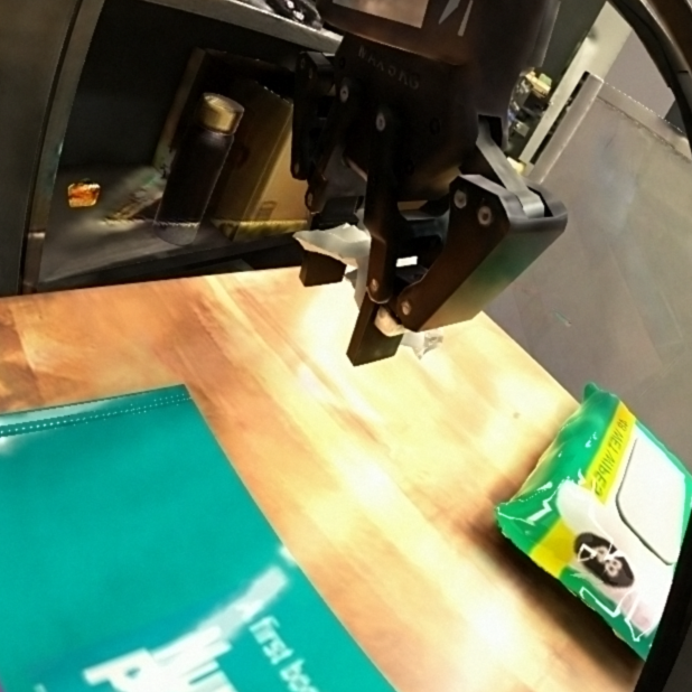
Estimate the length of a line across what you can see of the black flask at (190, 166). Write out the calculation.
True size ≈ 6.8 cm
Opposite edges: (174, 160), (217, 177)
Size in pixels = √((217 - 174)² + (177 - 160)²) = 46 px
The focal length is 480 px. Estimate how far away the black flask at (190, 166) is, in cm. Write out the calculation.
Distance from the camera = focal length · true size / size in pixels = 480 · 6.8 / 46 = 71.0 cm
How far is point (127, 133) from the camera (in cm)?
82.2
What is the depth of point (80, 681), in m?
0.080
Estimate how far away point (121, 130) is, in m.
0.807
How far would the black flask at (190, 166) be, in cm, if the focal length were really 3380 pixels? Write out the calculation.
Distance from the camera = focal length · true size / size in pixels = 3380 · 6.8 / 46 = 499.7 cm
